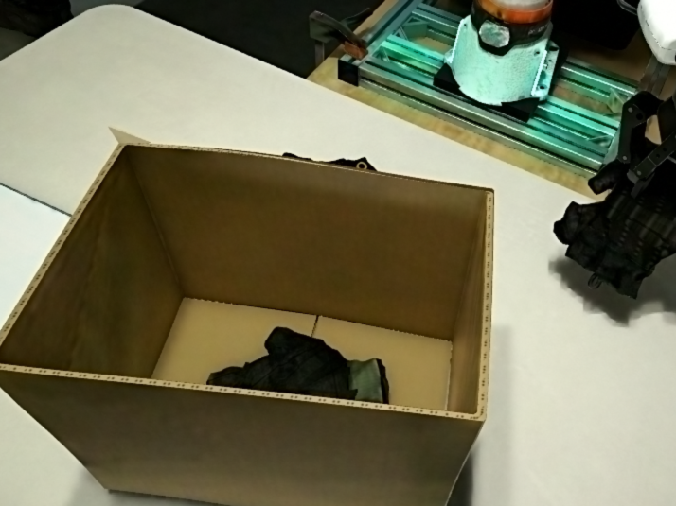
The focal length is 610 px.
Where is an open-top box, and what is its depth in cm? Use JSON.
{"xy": [160, 207], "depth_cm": 50.7}
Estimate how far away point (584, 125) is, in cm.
100.3
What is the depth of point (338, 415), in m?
0.346
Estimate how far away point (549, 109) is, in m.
1.016
